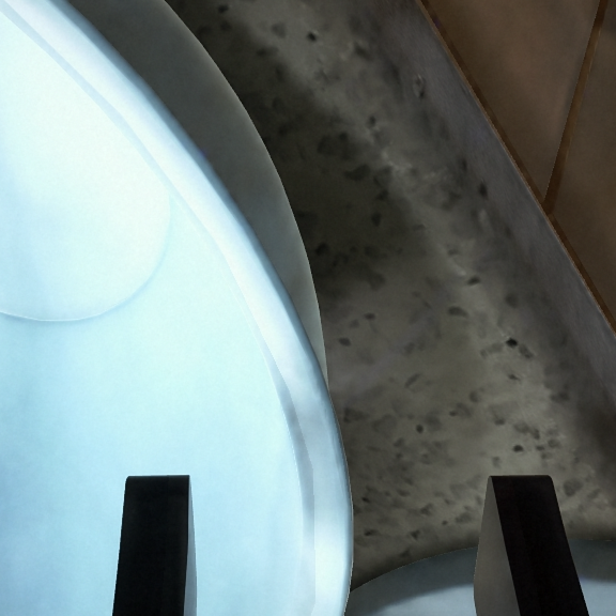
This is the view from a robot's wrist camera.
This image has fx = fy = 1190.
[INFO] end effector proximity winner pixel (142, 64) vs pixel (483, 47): Pixel (142, 64)
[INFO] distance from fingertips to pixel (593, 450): 10.3 cm
